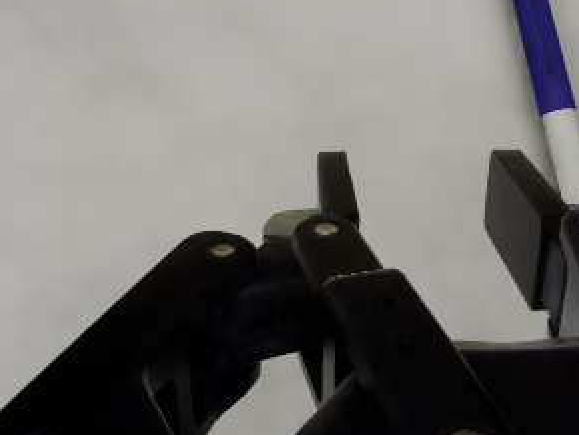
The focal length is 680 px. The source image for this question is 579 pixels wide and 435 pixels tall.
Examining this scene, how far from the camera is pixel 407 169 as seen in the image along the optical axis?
24.0 centimetres

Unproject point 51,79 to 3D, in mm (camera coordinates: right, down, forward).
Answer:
(-88, -52, 247)

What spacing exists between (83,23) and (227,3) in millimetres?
55

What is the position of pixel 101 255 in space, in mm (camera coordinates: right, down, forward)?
(-65, 12, 239)

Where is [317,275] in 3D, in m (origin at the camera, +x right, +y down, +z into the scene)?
(0.004, 0.009, 0.109)

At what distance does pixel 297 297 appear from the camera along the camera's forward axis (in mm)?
120

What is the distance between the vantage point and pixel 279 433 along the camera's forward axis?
0.230 meters

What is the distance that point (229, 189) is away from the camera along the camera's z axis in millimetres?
241

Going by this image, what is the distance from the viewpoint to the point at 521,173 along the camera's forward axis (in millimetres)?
149

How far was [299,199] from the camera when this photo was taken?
240 mm

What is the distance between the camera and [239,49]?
247 mm

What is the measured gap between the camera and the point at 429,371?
8.2 centimetres

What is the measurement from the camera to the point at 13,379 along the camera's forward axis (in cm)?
23.5
